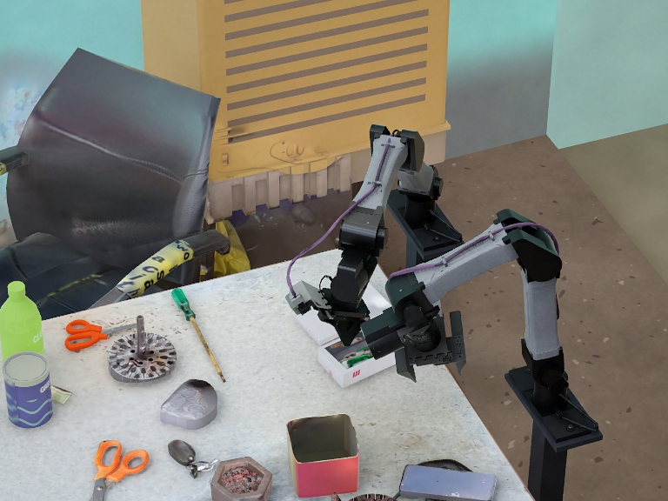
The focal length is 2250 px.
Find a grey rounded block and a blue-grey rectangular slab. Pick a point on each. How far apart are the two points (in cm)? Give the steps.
Grey rounded block: pixel (195, 393), depth ≈ 427.4 cm
Blue-grey rectangular slab: pixel (429, 483), depth ≈ 410.1 cm
Gap across the image ≈ 46.2 cm
Depth gap = 427.4 - 410.1 = 17.3 cm
Straight-line distance = sqrt(gap across the image^2 + depth gap^2) = sqrt(46.2^2 + 17.3^2) = 49.3 cm
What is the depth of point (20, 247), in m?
5.128
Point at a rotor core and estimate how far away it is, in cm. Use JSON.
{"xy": [126, 368], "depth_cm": 433.1}
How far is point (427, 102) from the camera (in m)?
5.429
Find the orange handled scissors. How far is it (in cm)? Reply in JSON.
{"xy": [115, 472], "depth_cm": 412.9}
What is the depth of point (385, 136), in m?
4.324
